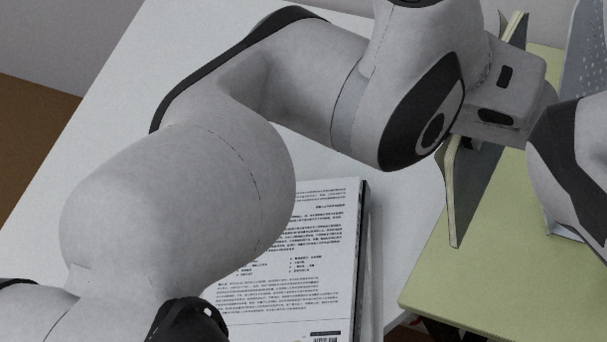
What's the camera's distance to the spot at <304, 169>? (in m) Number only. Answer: 1.90
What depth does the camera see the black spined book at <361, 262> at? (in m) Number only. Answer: 1.76
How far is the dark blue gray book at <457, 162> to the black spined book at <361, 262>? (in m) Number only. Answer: 0.37
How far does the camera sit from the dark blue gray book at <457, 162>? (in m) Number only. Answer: 1.42
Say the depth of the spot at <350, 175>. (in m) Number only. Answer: 1.88
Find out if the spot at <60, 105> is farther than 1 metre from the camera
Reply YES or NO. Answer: YES
